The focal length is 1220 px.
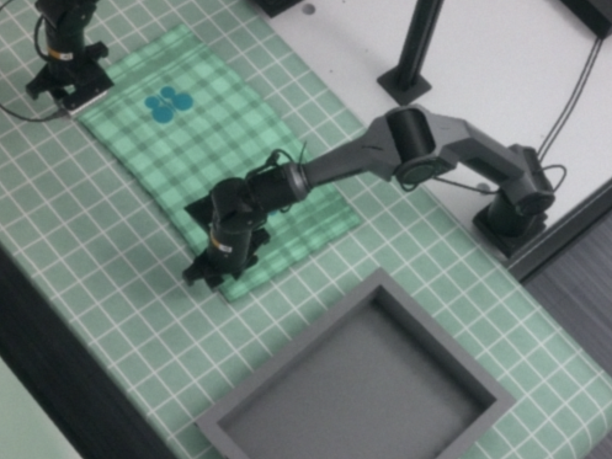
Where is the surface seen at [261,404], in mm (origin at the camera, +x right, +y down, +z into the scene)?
(-66, 261, 1823)

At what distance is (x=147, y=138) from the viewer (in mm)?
2013

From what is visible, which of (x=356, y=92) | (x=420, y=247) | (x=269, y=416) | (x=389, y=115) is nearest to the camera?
(x=389, y=115)

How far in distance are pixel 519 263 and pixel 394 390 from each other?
92.6cm

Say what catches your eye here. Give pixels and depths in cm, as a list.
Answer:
- tub (404, 401): 184.8 cm

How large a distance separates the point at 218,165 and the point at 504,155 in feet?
1.614

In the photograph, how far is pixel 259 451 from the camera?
1789mm

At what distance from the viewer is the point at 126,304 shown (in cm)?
188.0

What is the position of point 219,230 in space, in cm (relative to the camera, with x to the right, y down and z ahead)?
(-12.0, 0.2, 171.2)

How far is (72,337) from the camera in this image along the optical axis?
2.637 metres

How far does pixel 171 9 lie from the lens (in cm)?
214.4

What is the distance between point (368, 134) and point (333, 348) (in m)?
0.383

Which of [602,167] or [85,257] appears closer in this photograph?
[85,257]

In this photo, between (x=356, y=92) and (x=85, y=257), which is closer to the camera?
(x=85, y=257)

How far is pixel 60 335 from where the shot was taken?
263.7cm

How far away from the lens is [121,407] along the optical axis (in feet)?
8.454

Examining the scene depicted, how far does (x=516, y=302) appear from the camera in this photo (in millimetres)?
1954

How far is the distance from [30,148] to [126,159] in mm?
153
